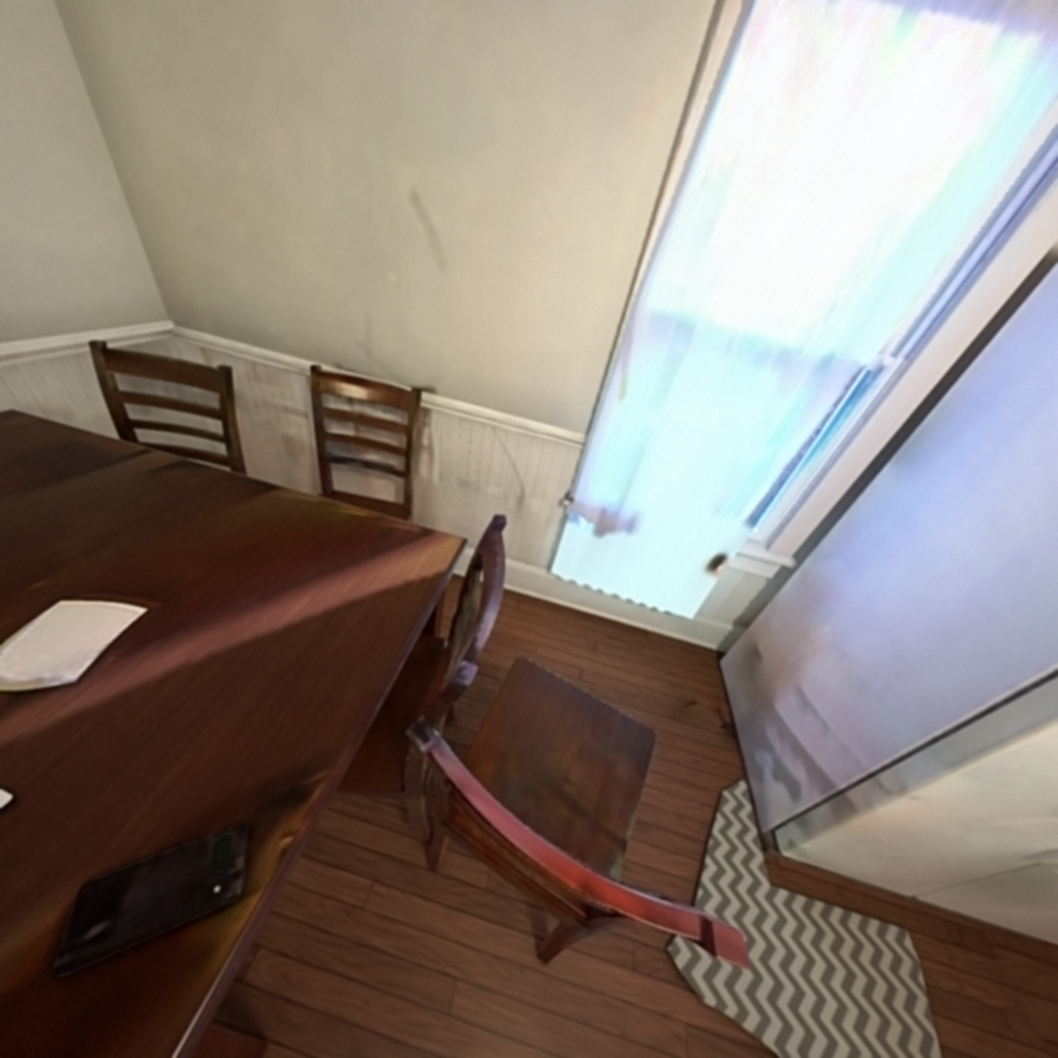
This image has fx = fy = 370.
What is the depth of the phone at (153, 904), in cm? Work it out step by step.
Actual size ≈ 9.0 cm
Endpoints: (135, 863), (165, 931)
Size in the image = sqrt((165 - 135)^2 + (931 - 863)^2) = 74 px
Distance = focal length * actual size / size in the image = 370 * 9.0 / 74 = 45.0 cm
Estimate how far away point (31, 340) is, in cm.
117.8
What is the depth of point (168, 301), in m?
1.496
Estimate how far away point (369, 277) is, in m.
1.292
